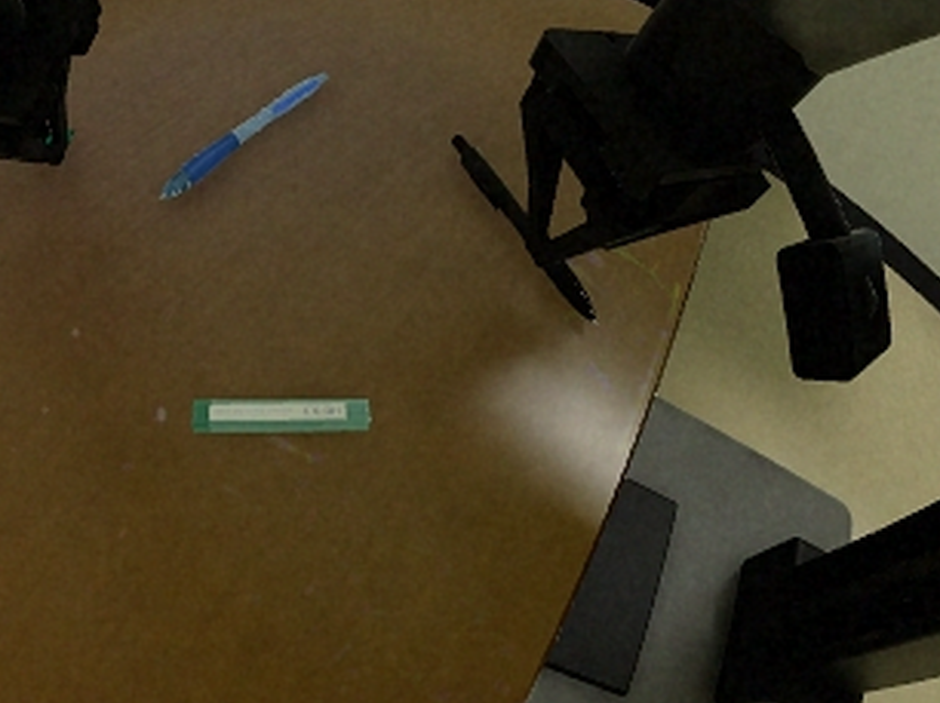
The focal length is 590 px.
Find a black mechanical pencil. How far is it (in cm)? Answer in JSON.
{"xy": [489, 182], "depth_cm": 29.5}
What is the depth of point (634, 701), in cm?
44.9
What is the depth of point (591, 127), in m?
0.18
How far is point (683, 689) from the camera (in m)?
0.46
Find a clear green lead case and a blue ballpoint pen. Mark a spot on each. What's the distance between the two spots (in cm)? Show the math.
Clear green lead case: pixel (351, 412), depth ≈ 21.4 cm
Blue ballpoint pen: pixel (207, 167), depth ≈ 25.7 cm
Gap across the image ≈ 14.5 cm
Depth gap = 25.7 - 21.4 = 4.3 cm
Total distance = √(gap across the image² + depth gap²) = √(14.5² + 4.3²) = 15.1 cm
